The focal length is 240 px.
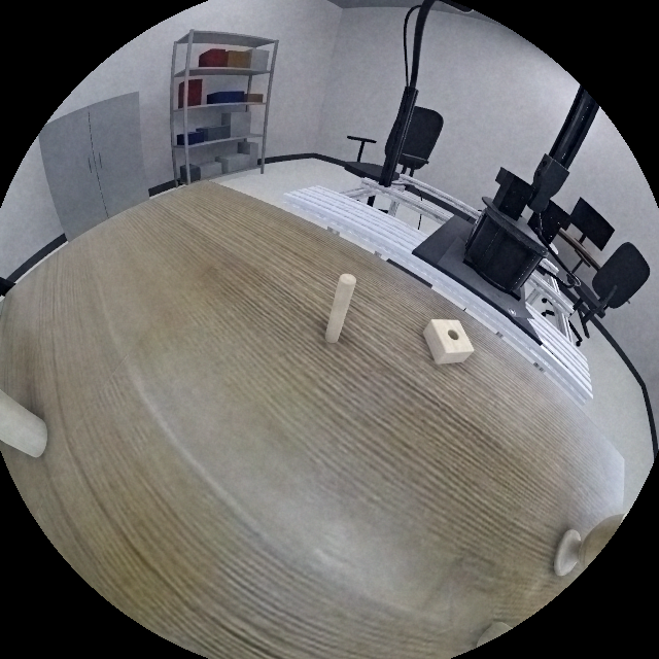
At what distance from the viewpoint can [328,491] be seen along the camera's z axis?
0.327 feet

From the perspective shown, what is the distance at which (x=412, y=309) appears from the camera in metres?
0.193

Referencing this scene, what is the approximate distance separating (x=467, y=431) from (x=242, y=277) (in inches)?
7.91

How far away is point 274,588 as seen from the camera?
6.2 cm

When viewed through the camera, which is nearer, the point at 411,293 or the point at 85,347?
the point at 85,347

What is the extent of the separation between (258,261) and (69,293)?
0.685 feet

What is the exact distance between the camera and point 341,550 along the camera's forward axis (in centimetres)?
8.0

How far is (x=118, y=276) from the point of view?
0.535ft

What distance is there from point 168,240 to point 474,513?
345 mm

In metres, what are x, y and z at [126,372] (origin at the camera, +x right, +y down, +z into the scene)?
(-0.130, 0.027, 0.114)

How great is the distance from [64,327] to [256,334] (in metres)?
0.184

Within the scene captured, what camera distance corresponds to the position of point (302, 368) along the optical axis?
0.467 ft

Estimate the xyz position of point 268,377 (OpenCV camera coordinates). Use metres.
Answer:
(-0.035, 0.028, 0.134)

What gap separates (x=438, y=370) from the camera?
0.516 ft

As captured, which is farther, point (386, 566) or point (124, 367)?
point (124, 367)

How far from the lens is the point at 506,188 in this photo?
178 millimetres

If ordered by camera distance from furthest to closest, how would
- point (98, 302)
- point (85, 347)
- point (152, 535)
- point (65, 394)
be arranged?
point (98, 302) > point (85, 347) > point (65, 394) > point (152, 535)
